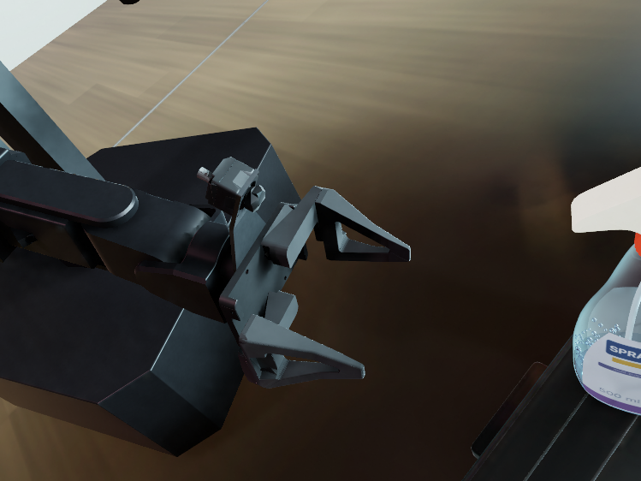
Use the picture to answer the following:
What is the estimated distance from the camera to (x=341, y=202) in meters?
0.38

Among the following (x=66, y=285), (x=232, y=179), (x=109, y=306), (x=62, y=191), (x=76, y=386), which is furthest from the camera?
(x=66, y=285)

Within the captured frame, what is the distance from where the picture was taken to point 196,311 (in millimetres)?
390

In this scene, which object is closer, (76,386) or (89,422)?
(76,386)

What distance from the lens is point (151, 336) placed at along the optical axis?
2.353ft

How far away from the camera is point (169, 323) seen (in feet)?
2.37

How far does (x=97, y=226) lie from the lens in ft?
1.27

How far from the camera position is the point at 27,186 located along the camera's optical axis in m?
0.41

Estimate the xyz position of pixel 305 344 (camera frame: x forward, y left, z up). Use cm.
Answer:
(31.1, 1.0, -6.6)

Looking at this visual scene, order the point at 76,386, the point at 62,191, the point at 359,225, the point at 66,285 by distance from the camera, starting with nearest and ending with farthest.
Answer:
1. the point at 359,225
2. the point at 62,191
3. the point at 76,386
4. the point at 66,285

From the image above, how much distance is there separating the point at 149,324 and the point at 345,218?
1.571 feet

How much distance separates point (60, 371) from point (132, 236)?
0.48m

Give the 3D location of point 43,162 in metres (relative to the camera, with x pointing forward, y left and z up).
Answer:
(0.834, 0.489, 0.138)

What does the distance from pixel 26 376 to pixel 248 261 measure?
24.55 inches

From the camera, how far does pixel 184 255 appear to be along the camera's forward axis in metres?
0.38

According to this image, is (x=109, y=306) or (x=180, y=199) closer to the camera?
(x=109, y=306)

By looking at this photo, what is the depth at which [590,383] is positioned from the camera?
0.40 metres

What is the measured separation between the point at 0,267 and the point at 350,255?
0.94 m

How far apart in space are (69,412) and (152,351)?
26.5 centimetres

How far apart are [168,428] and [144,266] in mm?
484

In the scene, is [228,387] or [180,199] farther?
[180,199]

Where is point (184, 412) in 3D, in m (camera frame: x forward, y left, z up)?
(0.753, 0.214, -0.268)

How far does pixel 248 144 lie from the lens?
97.8cm
